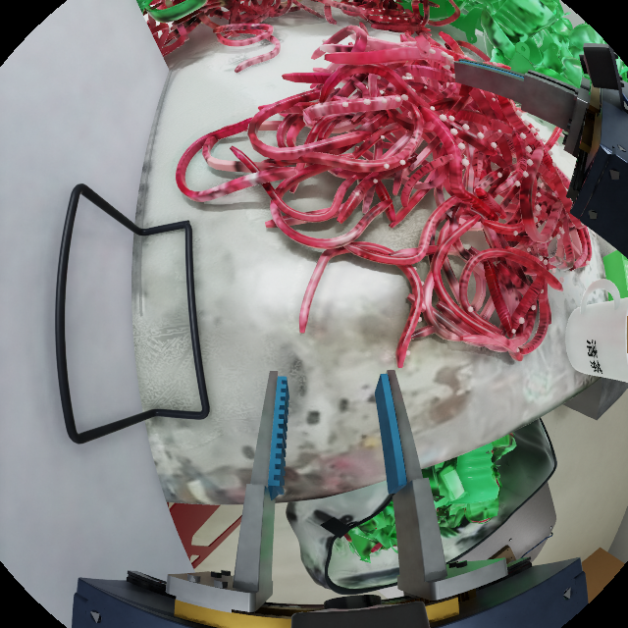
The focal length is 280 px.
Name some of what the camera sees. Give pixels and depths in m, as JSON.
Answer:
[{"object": "red strip", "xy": [410, 324], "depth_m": 0.175}]

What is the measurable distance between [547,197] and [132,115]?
15.27 inches

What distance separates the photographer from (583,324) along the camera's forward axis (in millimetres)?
160

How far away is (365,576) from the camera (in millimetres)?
302

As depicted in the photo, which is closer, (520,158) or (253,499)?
(253,499)

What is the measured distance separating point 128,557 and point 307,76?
14.46 inches

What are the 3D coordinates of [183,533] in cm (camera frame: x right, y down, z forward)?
(-28.9, 48.7, 42.6)

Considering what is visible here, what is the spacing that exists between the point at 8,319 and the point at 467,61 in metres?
0.304

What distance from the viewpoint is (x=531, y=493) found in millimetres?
282

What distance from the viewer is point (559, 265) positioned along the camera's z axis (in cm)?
15.8

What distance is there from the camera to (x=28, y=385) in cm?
8.0

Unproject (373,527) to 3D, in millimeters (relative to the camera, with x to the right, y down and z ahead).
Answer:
(86, 310, 309)

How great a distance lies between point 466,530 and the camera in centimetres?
31.3

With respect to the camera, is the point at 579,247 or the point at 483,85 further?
the point at 579,247

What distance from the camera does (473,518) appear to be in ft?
0.938

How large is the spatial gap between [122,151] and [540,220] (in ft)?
1.198

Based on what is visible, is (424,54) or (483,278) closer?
(424,54)

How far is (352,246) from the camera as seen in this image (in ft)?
0.575
